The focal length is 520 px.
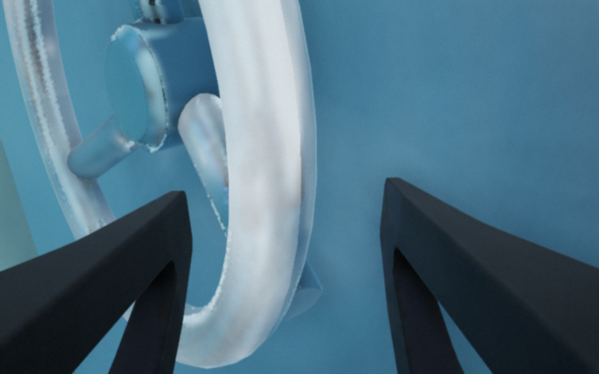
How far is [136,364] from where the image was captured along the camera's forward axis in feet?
0.28

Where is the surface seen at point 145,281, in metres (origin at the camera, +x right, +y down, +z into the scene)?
(-0.023, 0.014, 0.078)

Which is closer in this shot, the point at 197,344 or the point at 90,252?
the point at 90,252

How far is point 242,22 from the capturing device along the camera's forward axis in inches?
3.59

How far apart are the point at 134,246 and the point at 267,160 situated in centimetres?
3.3

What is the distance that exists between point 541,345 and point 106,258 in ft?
0.16

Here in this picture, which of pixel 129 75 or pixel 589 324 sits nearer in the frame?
pixel 589 324

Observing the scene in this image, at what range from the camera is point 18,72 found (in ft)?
0.72

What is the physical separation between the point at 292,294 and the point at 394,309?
3.5 centimetres

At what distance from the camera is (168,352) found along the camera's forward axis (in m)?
0.09

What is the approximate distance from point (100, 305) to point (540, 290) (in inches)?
1.90

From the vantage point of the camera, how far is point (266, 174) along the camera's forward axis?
9.9 cm

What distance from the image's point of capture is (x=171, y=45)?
0.513 feet

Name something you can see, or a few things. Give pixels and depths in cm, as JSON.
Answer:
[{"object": "shiny handwheel", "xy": [196, 101], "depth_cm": 15.8}]

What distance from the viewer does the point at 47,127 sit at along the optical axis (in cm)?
22.3

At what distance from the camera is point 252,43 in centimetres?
9.2

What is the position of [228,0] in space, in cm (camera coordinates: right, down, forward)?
(-1.2, -3.3, 9.1)

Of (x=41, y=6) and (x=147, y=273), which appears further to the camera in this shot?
(x=41, y=6)
